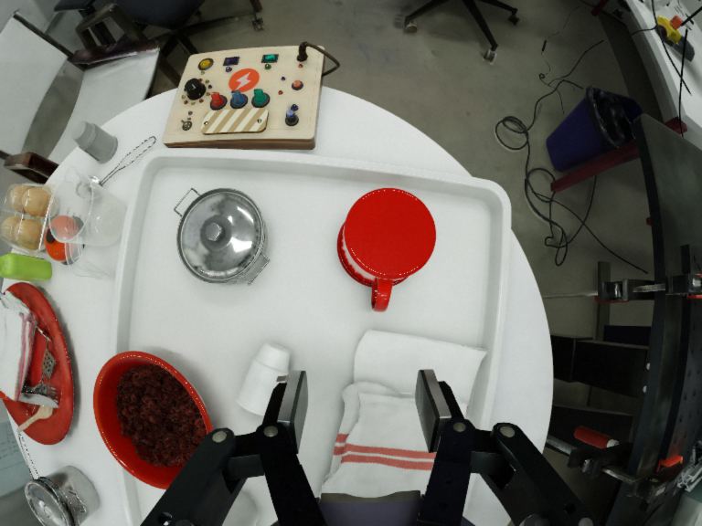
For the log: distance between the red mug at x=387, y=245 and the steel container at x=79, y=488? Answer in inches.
21.6 in
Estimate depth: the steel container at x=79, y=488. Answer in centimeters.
26.2 cm
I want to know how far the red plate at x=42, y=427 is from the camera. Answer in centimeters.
28.3 cm
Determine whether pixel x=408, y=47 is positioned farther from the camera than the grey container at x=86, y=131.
Yes
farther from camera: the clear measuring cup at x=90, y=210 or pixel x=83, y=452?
Pixel x=83, y=452
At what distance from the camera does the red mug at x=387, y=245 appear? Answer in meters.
0.265 m
